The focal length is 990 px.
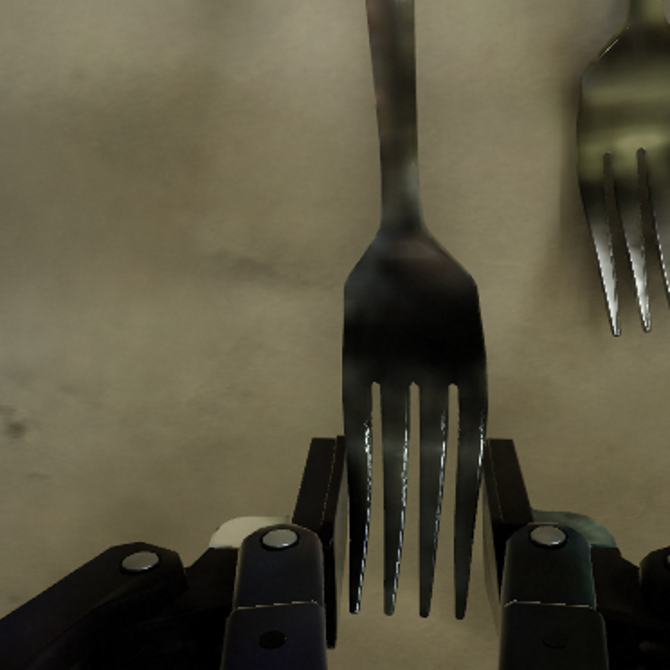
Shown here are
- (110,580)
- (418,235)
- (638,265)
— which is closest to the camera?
(110,580)

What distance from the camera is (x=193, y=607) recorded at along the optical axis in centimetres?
14.1

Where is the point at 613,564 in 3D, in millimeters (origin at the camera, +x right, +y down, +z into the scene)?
(41, 34, 146)

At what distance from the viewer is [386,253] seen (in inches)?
6.65

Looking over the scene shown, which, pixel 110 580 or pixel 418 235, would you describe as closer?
pixel 110 580

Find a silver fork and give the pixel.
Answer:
[418, 332]

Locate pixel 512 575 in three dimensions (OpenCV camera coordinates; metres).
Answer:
(0.024, 0.032, 0.135)

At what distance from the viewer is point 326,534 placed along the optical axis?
154mm

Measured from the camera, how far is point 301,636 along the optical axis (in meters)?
0.118

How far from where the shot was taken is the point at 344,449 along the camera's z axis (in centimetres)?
18.1

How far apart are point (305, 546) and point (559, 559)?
0.117 feet

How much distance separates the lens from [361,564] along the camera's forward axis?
17.6 centimetres

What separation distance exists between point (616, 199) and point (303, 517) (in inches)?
3.85

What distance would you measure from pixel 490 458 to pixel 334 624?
4.0 centimetres

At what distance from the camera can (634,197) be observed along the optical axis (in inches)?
8.06

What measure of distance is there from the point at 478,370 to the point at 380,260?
0.026m

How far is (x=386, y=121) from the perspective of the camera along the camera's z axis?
6.26 inches

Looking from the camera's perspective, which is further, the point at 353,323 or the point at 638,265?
the point at 638,265
